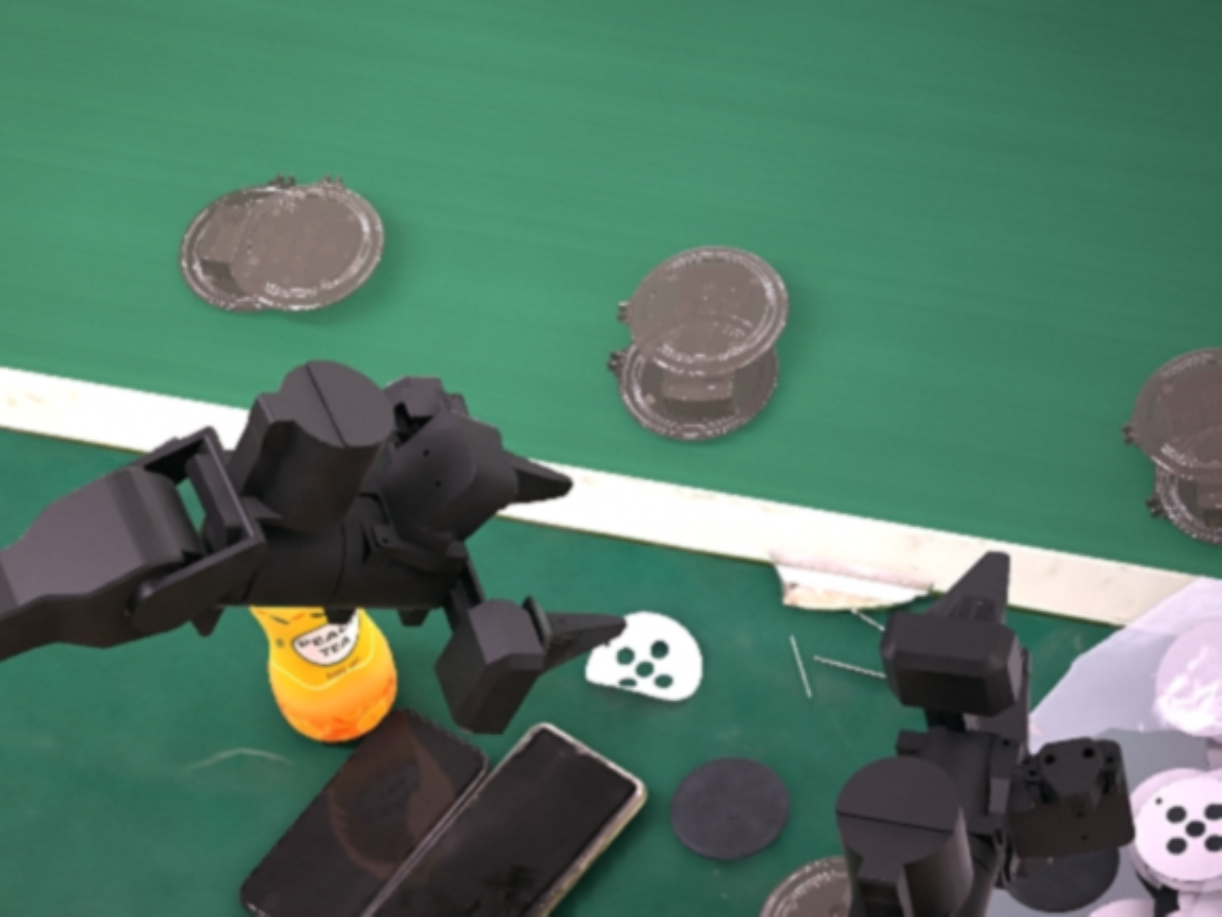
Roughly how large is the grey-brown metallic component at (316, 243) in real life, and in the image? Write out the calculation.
True size ~ 10.7 cm
Edge pixels: (205, 275), (381, 225)
Size in the image = sqrt((381 - 205)**2 + (275 - 225)**2) = 183 px
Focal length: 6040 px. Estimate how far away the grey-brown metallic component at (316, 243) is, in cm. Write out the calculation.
Distance from the camera = focal length * true size / size in the image = 6040 * 10.7 / 183 = 353.2 cm
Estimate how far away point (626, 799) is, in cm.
322.6
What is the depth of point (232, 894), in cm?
325.3
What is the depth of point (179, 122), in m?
3.588
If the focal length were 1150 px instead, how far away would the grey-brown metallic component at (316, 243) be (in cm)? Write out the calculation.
Distance from the camera = focal length * true size / size in the image = 1150 * 10.7 / 183 = 67.2 cm
